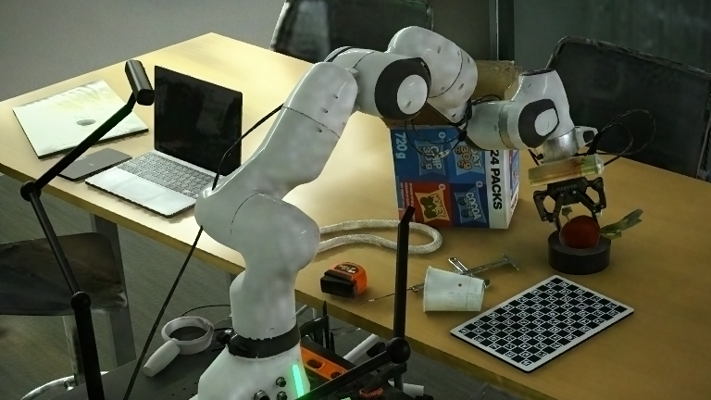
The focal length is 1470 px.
Estimate depth: the cup at column 459, row 291. Answer in a sentence.
=> Its depth is about 2.79 m.
Compute the norm of the vector from the open laptop at column 203, row 139 to point column 598, row 394. Tell me briefly.
=> About 1.28 m, straight-line.
Point column 576, row 118 and the grey metal caliper at column 509, row 259: which one is nearer to the camera? Answer in a sentence.
=> The grey metal caliper at column 509, row 259 sits closer.
